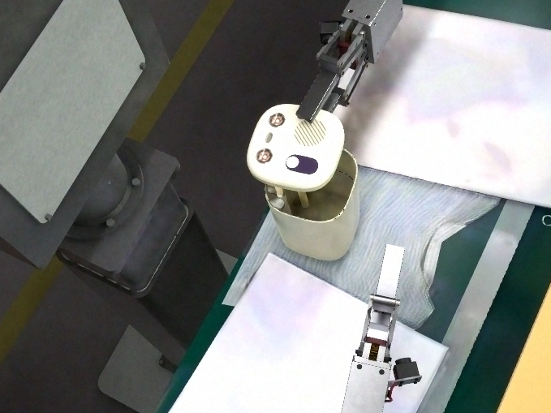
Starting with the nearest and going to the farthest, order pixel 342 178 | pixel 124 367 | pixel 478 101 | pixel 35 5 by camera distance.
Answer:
pixel 35 5 → pixel 342 178 → pixel 478 101 → pixel 124 367

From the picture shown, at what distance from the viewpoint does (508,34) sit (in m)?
1.247

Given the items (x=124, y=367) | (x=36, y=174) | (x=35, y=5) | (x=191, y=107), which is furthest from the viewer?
(x=191, y=107)

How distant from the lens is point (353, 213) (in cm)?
106.7

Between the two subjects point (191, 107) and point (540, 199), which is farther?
point (191, 107)

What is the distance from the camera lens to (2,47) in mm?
622

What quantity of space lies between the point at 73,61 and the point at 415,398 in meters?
0.626

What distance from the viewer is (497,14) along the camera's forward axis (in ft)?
4.158

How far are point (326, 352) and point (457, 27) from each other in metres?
0.553

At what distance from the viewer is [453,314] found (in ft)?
3.584

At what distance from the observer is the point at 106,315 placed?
1.939 m

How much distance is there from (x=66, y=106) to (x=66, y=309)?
1.312m

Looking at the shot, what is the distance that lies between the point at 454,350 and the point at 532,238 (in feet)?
0.653

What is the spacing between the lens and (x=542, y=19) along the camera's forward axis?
1.255 m

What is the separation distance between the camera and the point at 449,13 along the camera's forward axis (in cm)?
127.3

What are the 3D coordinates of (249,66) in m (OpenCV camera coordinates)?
(-0.071, -0.379, 2.170)

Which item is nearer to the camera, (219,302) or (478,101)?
(219,302)

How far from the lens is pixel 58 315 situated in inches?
76.86

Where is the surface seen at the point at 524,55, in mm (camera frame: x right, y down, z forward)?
(377, -229, 1229)

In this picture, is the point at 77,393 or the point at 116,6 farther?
the point at 77,393

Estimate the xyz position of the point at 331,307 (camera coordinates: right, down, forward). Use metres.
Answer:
(0.077, 0.140, 1.108)

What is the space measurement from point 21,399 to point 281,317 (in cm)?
103.1

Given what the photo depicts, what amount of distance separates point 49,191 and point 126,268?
0.290 meters
